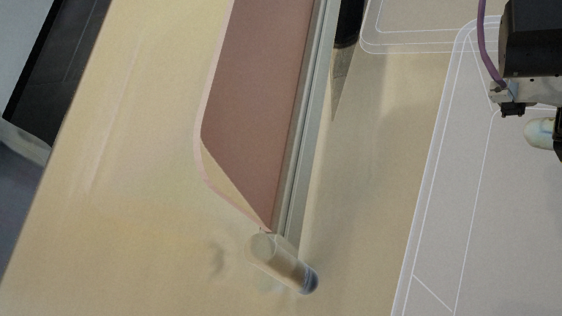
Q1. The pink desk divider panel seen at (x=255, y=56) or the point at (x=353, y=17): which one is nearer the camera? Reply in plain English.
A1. The pink desk divider panel seen at (x=255, y=56), I think.

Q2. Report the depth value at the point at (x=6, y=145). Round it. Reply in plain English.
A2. Somewhere near 140 centimetres.

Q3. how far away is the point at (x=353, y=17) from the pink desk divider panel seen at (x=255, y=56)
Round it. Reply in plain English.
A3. I get 36 centimetres.

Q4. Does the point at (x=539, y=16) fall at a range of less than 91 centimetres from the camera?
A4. yes

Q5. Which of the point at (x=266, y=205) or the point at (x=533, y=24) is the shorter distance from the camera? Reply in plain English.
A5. The point at (x=533, y=24) is nearer the lens.

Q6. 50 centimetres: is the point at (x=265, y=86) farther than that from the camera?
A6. yes

